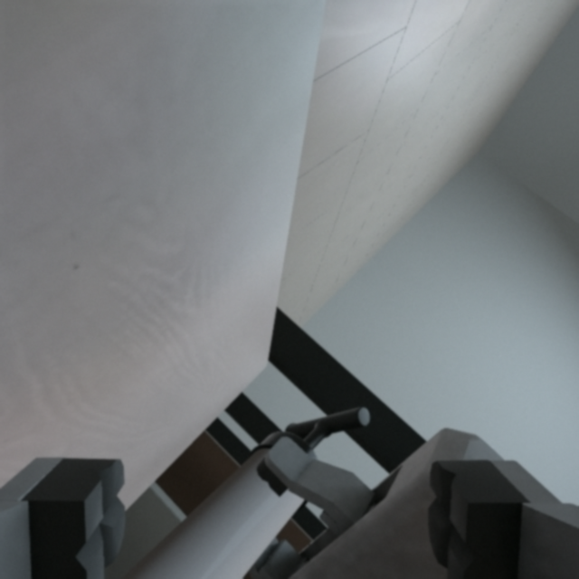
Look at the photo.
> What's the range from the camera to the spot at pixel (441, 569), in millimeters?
Estimated at 172 millimeters.
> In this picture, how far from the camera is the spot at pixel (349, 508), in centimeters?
Somewhere near 20.2 centimeters.
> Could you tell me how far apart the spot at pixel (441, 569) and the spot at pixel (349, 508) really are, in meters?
~0.043 meters
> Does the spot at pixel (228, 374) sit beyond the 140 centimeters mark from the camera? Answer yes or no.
No
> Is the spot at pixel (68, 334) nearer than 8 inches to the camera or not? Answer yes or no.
No
